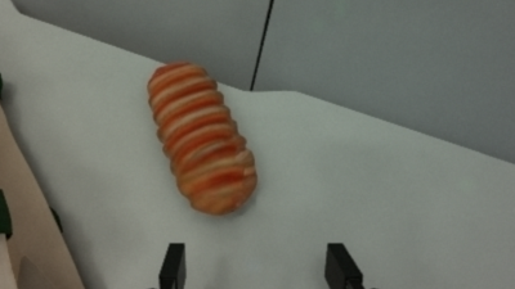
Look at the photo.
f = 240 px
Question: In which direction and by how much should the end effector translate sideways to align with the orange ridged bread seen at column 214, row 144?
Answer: That's 0.023 m left.

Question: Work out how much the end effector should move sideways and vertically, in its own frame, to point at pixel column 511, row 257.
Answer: Go 0.207 m right and 0.063 m down.

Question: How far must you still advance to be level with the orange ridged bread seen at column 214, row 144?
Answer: The orange ridged bread seen at column 214, row 144: 0.085 m.

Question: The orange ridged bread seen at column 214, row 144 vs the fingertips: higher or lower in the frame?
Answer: In the frame, the orange ridged bread seen at column 214, row 144 appears higher than the fingertips.

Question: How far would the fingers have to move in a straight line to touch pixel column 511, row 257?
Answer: Distance is 0.227 m.

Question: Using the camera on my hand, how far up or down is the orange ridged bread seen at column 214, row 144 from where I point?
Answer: About 0.024 m up.

